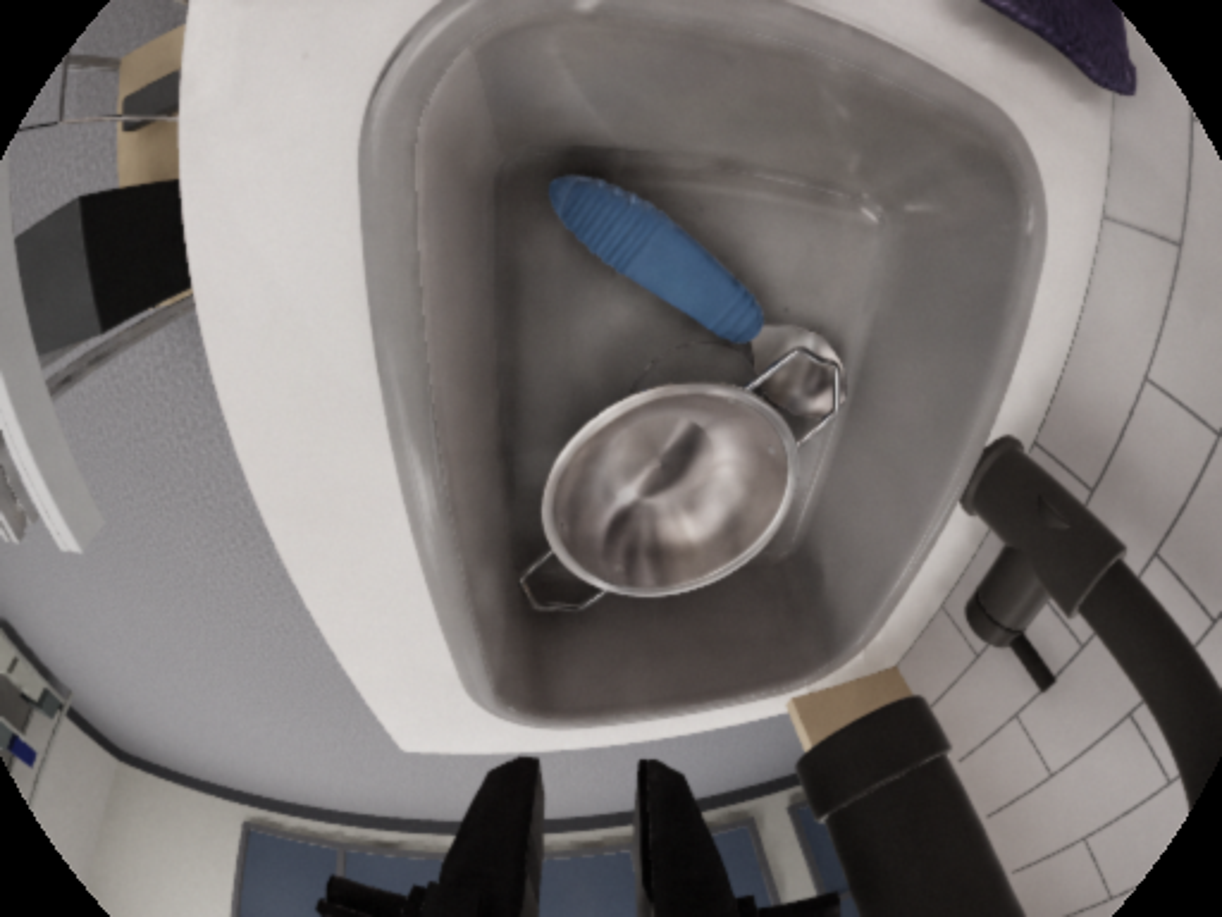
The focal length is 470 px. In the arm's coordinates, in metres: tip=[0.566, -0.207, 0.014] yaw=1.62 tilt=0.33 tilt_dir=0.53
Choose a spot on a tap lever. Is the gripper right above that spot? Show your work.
Tap lever: at (1008, 636)
Going straight down, the gripper lands at: (556, 536)
Offset right in the picture ~ 0.158 m
Offset up in the picture ~ -0.006 m
Picture right, in the arm's axes = (cos(yaw), sin(yaw)) = (cos(1.62), sin(1.62)) = (-0.049, 0.999)
Picture up, in the arm's axes = (-sin(yaw), cos(yaw)) = (-0.999, -0.049)
Move = offset right * picture right + offset up * picture up = 0.158 * (-0.049, 0.999) + (-0.006) * (-0.999, -0.049) = (-0.002, 0.158) m
New position = tip + move = (0.566, -0.207) + (-0.002, 0.158) = (0.564, -0.049) m
Distance to move = sqrt((-0.002)**2 + 0.158**2) = 0.158 m
Lined up (within 0.02 m)? 0.158 >= 0.02, so no
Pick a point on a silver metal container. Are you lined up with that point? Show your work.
Silver metal container: at (710, 452)
Going straight down, the gripper lands at: (556, 536)
Offset right in the picture ~ 0.066 m
Offset up in the picture ~ 0.014 m
Picture right, in the arm's axes = (cos(yaw), sin(yaw)) = (cos(1.62), sin(1.62)) = (-0.049, 0.999)
Picture up, in the arm's axes = (-sin(yaw), cos(yaw)) = (-0.999, -0.049)
Move = offset right * picture right + offset up * picture up = 0.066 * (-0.049, 0.999) + 0.014 * (-0.999, -0.049) = (-0.017, 0.065) m
New position = tip + move = (0.566, -0.207) + (-0.017, 0.065) = (0.549, -0.142) m
Distance to move = sqrt((-0.017)**2 + 0.065**2) = 0.067 m
Lined up (within 0.02 m)? 0.067 >= 0.02, so no
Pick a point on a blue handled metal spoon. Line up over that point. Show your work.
Blue handled metal spoon: at (702, 294)
Going straight down, the gripper lands at: (556, 536)
Offset right in the picture ~ 0.051 m
Offset up in the picture ~ 0.083 m
Picture right, in the arm's axes = (cos(yaw), sin(yaw)) = (cos(1.62), sin(1.62)) = (-0.049, 0.999)
Picture up, in the arm's axes = (-sin(yaw), cos(yaw)) = (-0.999, -0.049)
Move = offset right * picture right + offset up * picture up = 0.051 * (-0.049, 0.999) + 0.083 * (-0.999, -0.049) = (-0.085, 0.047) m
New position = tip + move = (0.566, -0.207) + (-0.085, 0.047) = (0.481, -0.160) m
Distance to move = sqrt((-0.085)**2 + 0.047**2) = 0.097 m
Lined up before moving (within 0.02 m)? 0.097 >= 0.02, so no
